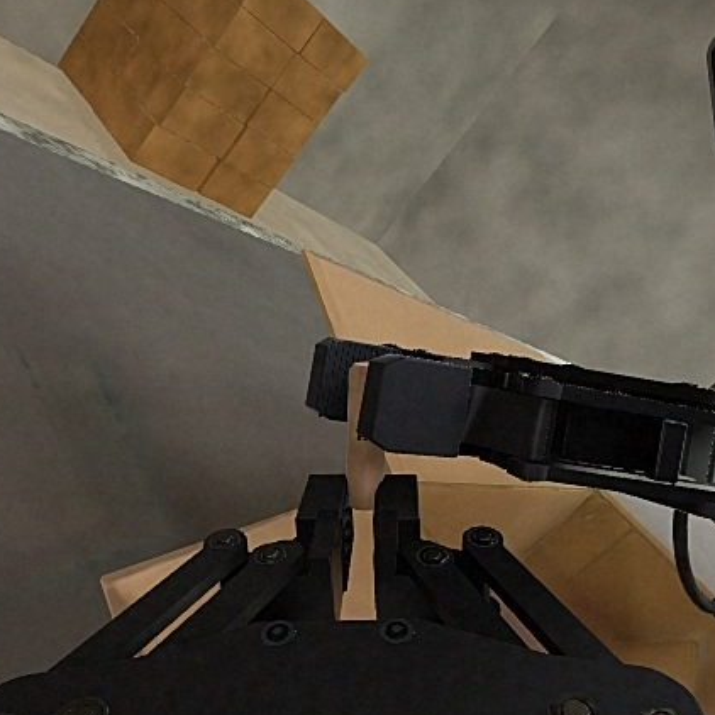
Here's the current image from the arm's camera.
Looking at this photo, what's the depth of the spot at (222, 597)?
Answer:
roughly 4.2 inches
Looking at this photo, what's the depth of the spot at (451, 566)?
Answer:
roughly 4.4 inches
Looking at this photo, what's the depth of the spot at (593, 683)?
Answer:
roughly 3.2 inches
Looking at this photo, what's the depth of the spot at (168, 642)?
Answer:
roughly 3.9 inches
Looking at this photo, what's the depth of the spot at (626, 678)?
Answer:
roughly 3.3 inches
